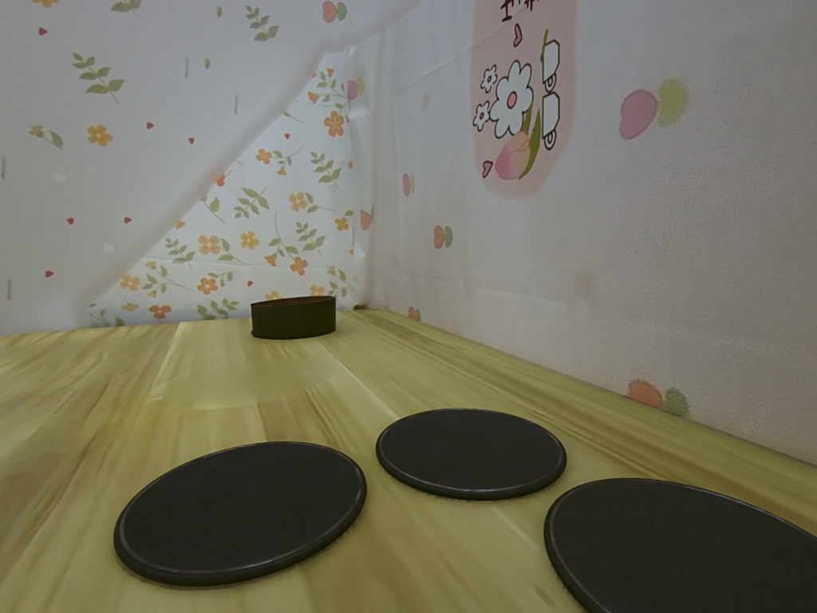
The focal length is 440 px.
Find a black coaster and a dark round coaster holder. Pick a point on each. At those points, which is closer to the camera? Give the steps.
Black coaster: pixel (469, 455), depth ~ 24.5 cm
Dark round coaster holder: pixel (300, 312), depth ~ 57.0 cm
Comparison: 24.5 < 57.0
Answer: black coaster
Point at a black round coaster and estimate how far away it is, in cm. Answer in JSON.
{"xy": [258, 490], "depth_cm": 21.1}
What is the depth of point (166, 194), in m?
0.696
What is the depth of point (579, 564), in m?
0.161
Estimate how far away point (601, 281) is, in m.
0.363
